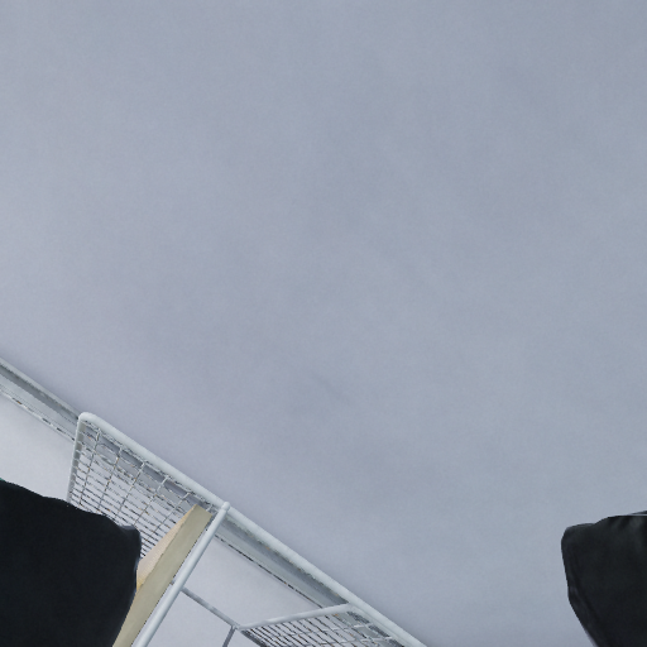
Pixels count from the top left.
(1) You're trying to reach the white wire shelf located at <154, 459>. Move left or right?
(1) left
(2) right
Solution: 1
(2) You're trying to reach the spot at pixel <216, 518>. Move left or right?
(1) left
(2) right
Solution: 1
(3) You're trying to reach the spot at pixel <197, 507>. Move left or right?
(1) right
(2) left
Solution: 2
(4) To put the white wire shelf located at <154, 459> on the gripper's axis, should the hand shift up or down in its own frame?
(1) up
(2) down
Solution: 2
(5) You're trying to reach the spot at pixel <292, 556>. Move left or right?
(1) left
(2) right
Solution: 1
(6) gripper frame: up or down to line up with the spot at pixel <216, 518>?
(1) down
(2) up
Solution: 1
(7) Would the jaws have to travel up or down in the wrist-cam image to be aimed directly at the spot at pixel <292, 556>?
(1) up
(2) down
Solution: 2
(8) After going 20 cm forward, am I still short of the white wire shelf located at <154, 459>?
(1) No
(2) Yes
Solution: 1
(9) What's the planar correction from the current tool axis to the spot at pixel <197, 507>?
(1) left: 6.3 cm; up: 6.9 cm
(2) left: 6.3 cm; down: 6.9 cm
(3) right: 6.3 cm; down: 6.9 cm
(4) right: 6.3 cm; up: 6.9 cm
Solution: 2
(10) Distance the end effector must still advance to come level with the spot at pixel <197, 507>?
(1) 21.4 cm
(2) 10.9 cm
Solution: 2
